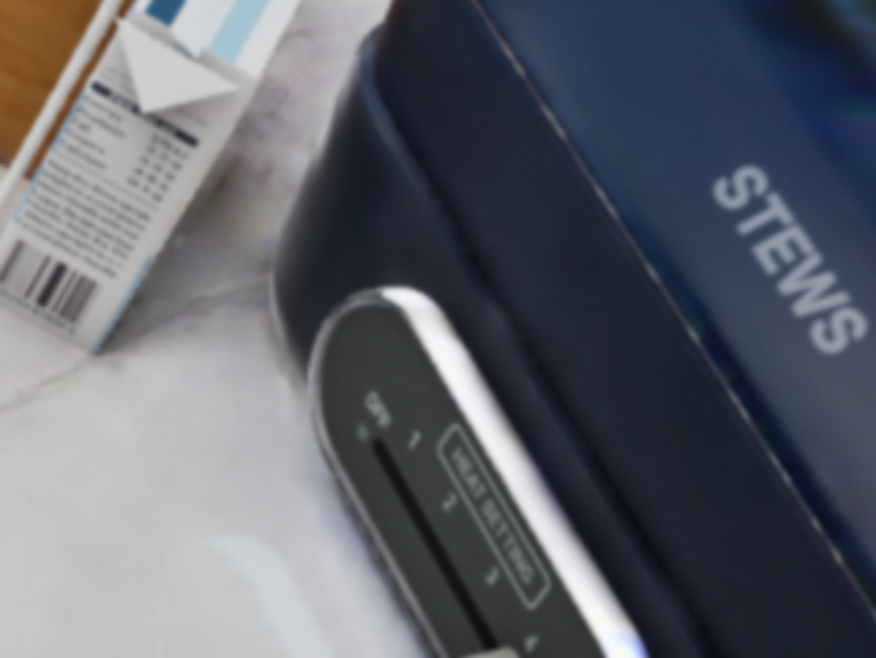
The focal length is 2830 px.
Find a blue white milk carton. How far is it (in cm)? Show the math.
Pixel: (88, 195)
Endpoints: (78, 98), (207, 172)
Apparent span = √((207 - 78)² + (172 - 98)²) = 149 px
Real span ≈ 3.9 cm
Depth = focal length × real span / apparent span = 2830 × 3.9 / 149 = 74.1 cm
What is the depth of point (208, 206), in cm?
87.3
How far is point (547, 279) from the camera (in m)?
0.727
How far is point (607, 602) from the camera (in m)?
0.705
